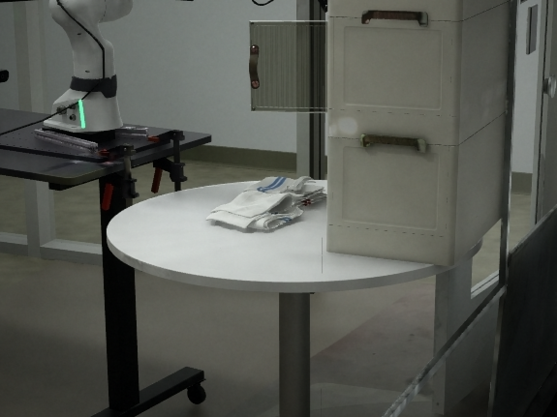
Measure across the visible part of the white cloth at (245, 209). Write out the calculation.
True size ≈ 19.0 cm
Endpoints: (219, 220), (287, 192)
Apparent size = √((287 − 219)² + (220 − 192)²) = 74 px
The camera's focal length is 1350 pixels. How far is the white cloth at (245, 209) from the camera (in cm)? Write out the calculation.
Depth = focal length × true size / apparent size = 1350 × 19.0 / 74 = 346.6 cm
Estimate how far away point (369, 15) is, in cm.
287.5
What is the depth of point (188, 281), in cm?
292.7
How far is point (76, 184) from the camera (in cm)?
336.0
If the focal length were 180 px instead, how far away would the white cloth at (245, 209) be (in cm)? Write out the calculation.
Depth = focal length × true size / apparent size = 180 × 19.0 / 74 = 46.2 cm
